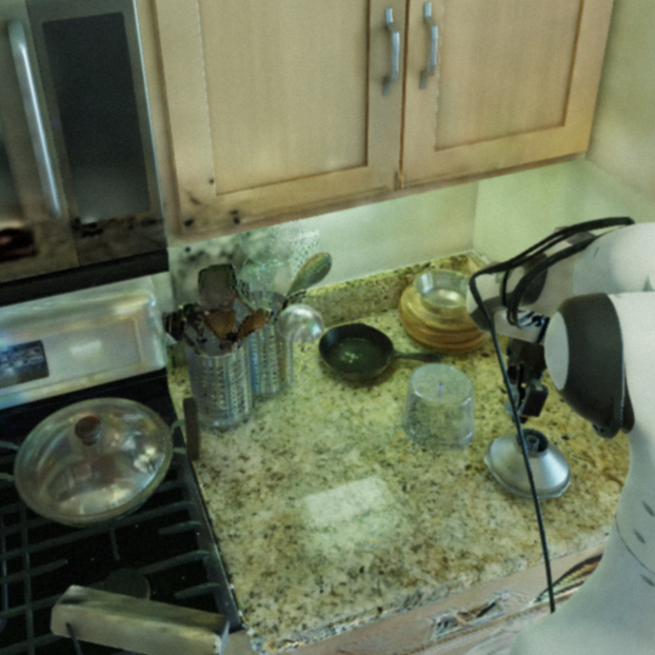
<question>closer to camera: the surface at (619, 521) or the surface at (351, 548)?</question>
<answer>The surface at (619, 521)</answer>
<question>What is the distance between the surface at (494, 431) and the surface at (302, 628), measured point to point? Use meters.</question>
<answer>About 0.53m</answer>
<question>Measure the straight-line distance from the pan lid at (83, 485) to the surface at (586, 542). Use meters.</question>
<answer>About 0.81m</answer>
<question>Farther one, the surface at (494, 431) or the surface at (302, 628)?</question>
<answer>The surface at (494, 431)</answer>
<question>Which is nearer to us in this shot, the surface at (358, 59) or the surface at (586, 542)?</question>
<answer>The surface at (358, 59)</answer>
<question>What's the distance from my viewpoint to the pan lid at (83, 485)? Use meters.</question>
<answer>About 1.21m</answer>
